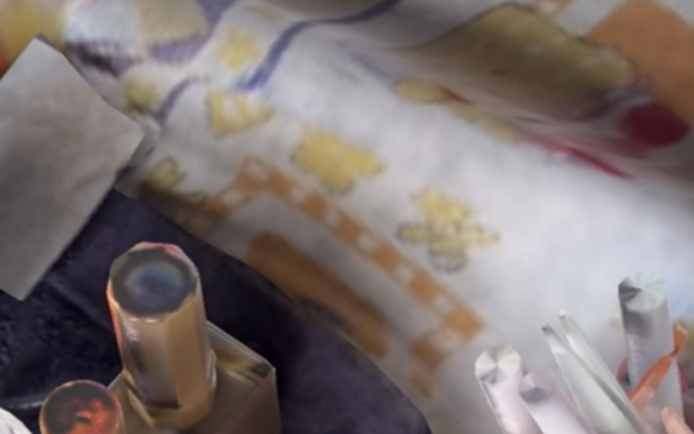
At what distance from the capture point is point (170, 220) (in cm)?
66.1

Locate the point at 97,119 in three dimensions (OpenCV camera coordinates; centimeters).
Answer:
(-5.8, -2.3, 68.0)

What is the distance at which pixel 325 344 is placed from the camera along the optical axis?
25.36 inches

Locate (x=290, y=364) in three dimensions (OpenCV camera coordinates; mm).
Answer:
(-13, 33, 647)

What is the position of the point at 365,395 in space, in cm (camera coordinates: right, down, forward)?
(0.4, 3.9, 64.0)

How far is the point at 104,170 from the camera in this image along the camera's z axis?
67.4 cm

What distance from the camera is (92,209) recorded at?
0.669m

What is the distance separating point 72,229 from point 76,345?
0.099ft

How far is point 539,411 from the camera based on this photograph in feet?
1.394

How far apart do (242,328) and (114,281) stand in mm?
92

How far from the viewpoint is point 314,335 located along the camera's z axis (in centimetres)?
64.5

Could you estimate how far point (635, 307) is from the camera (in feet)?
1.519

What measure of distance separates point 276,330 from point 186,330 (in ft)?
0.278

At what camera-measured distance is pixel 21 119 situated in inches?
26.75

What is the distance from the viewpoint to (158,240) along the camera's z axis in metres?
0.661
